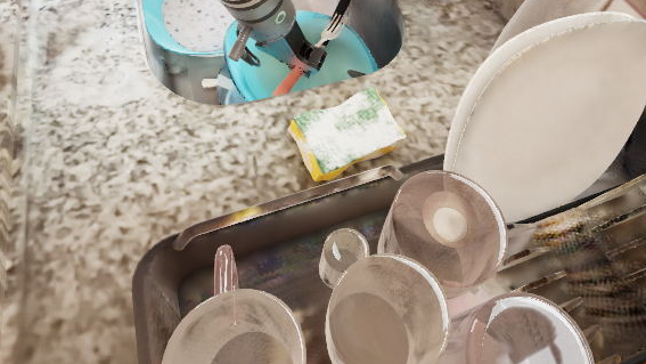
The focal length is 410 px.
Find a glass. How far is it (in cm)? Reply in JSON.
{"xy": [400, 329], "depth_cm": 22.0}
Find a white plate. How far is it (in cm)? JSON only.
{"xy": [547, 142], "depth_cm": 33.4}
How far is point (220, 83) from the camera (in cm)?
60.2
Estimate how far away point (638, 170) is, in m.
0.387
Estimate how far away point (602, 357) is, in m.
0.304
